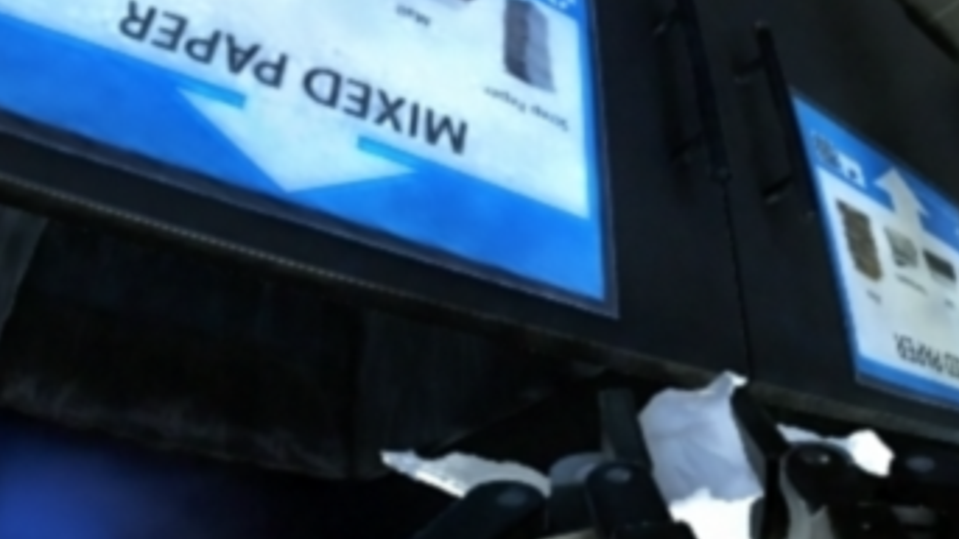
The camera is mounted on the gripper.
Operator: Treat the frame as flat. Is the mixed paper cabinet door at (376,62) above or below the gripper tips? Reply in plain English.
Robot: The mixed paper cabinet door at (376,62) appears above the gripper tips in the frame.
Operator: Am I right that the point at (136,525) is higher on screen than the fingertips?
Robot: No.
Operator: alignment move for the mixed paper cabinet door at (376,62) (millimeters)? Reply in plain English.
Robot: Aiming the tool tip at the mixed paper cabinet door at (376,62) without moving forward requires 94 millimeters to the left and 91 millimeters up.
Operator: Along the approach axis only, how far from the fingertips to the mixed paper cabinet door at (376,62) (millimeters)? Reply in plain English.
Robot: The mixed paper cabinet door at (376,62) lies ahead of the gripper tips, along the gripper axis, by 157 millimeters.
